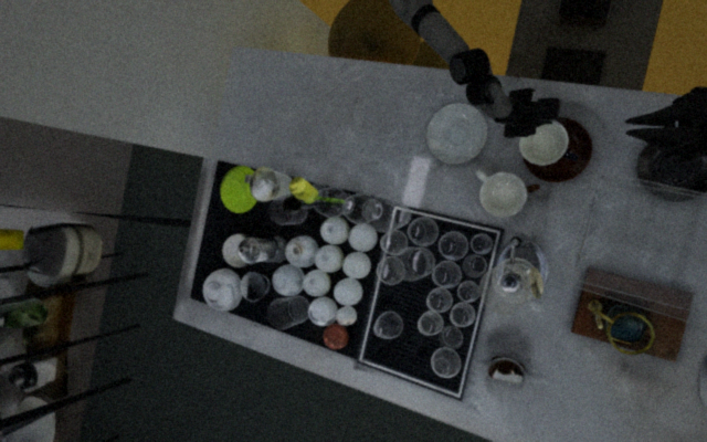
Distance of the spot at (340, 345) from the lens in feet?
4.7 ft.
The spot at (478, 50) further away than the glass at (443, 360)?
No.
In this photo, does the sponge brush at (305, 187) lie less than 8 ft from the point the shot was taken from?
Yes.
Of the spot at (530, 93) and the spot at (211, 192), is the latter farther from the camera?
Yes.
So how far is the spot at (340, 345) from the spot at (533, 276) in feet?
2.0 ft.
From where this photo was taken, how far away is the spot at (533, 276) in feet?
3.4 ft.
